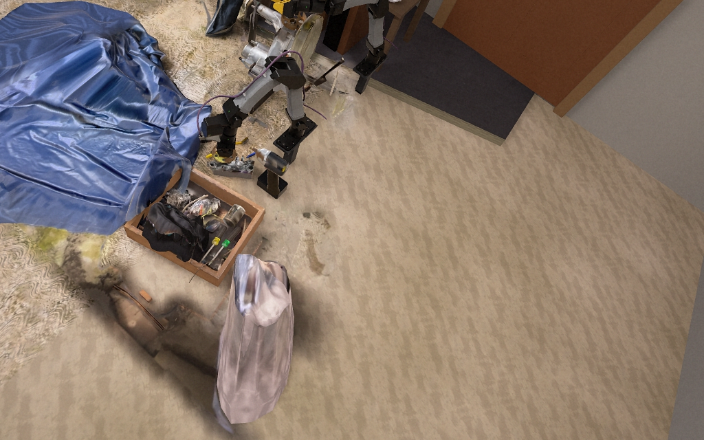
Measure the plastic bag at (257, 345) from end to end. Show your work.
Actual size: about 56.6 cm
Edge pixels: (246, 422), (270, 260)
Apparent size = sqrt((270 - 246)^2 + (422 - 260)^2) = 164 px
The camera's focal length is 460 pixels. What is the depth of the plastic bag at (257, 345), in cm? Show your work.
Depth = focal length * actual size / apparent size = 460 * 56.6 / 164 = 158.8 cm
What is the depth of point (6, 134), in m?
1.809
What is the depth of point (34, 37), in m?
1.881
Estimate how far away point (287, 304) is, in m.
1.640
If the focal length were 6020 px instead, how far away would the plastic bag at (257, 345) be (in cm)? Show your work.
Depth = focal length * actual size / apparent size = 6020 * 56.6 / 164 = 2077.6 cm
